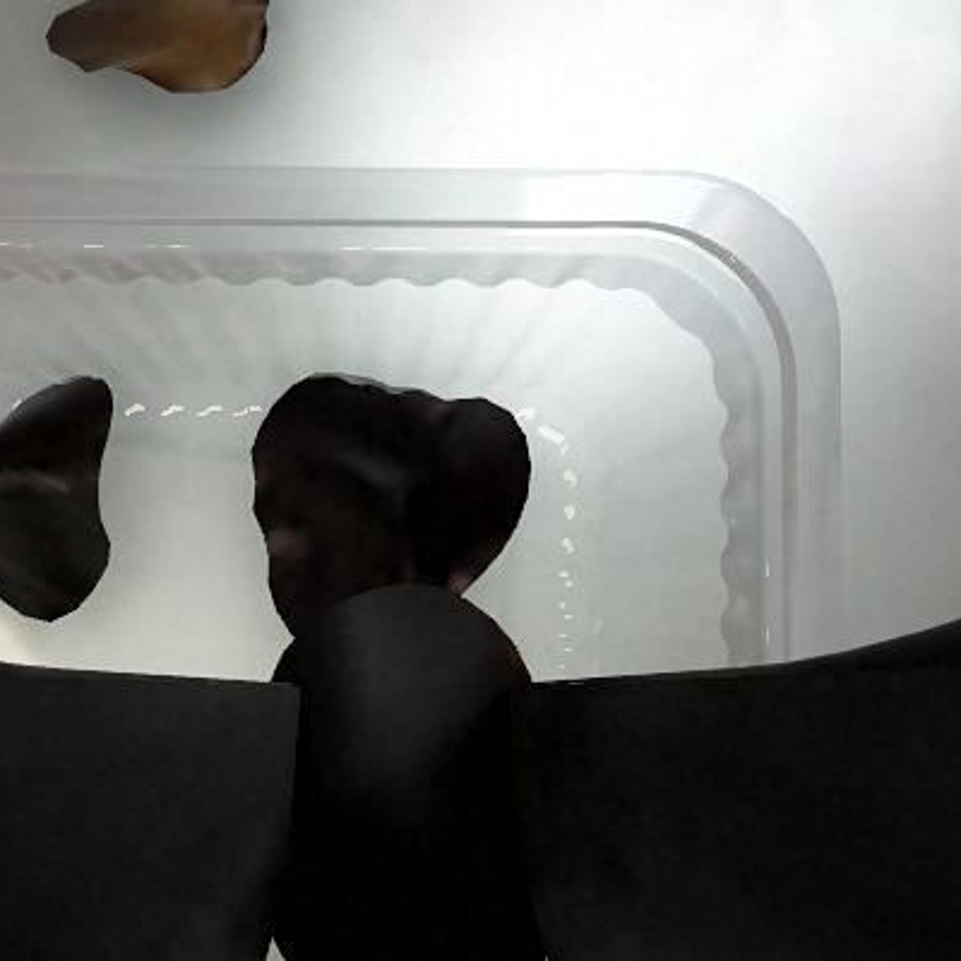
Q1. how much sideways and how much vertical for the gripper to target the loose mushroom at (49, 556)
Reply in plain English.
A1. Aligning the claw with the loose mushroom at (49, 556) in the gripper's frame takes 58 millimetres left and 14 millimetres up.

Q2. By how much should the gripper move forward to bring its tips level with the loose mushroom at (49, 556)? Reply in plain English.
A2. In the gripper's forward direction, the gap from the tips to the loose mushroom at (49, 556) measures 20 millimetres.

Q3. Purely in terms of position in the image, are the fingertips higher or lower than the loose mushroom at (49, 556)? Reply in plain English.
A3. In the image, the fingertips appear lower than the loose mushroom at (49, 556).

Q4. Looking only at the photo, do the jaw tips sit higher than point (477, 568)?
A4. No.

